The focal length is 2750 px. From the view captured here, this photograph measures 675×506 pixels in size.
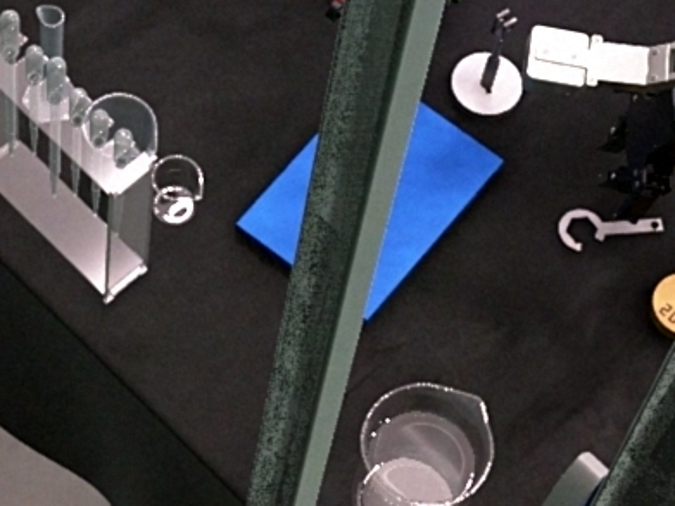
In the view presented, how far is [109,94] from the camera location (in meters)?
2.17

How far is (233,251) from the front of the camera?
2.12 metres

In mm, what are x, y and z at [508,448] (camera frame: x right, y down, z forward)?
(128, 146, 2074)

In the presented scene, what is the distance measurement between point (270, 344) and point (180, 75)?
0.24 m

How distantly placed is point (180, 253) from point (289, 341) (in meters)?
1.13

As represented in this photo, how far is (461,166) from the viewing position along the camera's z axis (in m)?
2.16

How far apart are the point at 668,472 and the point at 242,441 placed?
1245 mm

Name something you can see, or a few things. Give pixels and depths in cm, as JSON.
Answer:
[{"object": "grey disc", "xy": [485, 104], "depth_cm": 218.9}, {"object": "large glass beaker", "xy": [425, 498], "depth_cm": 196.3}]

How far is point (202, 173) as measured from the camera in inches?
84.61

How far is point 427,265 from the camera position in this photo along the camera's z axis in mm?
2134

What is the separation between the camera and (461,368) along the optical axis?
209.8 centimetres

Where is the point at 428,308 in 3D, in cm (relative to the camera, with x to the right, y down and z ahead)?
(7.0, 4.2, 211.8)

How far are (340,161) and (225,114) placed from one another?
4.338ft

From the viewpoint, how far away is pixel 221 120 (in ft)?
7.12

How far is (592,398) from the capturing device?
6.885 feet
